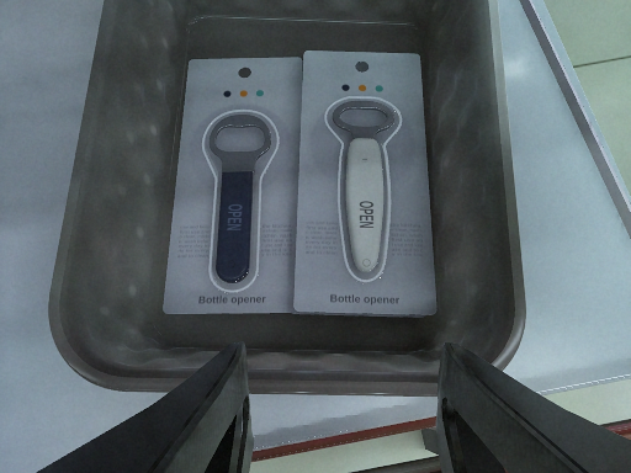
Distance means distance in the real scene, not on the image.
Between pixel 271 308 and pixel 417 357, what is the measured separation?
76 mm

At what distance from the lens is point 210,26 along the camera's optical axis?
298mm

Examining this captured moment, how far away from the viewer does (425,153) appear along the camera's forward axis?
0.257 metres

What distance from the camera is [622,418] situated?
918 millimetres

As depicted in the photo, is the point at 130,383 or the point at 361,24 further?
the point at 361,24

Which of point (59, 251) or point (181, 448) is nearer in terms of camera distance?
point (181, 448)

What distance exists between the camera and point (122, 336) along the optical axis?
7.98 inches

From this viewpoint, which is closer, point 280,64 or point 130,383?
point 130,383

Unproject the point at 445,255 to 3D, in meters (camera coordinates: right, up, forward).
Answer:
(0.067, -0.010, 0.233)

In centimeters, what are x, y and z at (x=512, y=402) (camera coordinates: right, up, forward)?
(3.1, -2.6, 7.1)

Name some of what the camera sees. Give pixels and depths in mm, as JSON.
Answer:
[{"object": "white handled packaged bottle opener", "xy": [343, 238], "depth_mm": 237}]

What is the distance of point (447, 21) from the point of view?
0.266 metres

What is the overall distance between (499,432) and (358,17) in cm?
28.6

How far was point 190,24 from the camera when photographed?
0.296 meters

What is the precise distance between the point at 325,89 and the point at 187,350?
0.167 meters

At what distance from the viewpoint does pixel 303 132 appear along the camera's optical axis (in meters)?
0.261

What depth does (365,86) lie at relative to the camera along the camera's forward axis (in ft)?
0.892

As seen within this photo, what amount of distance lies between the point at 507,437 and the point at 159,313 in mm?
201
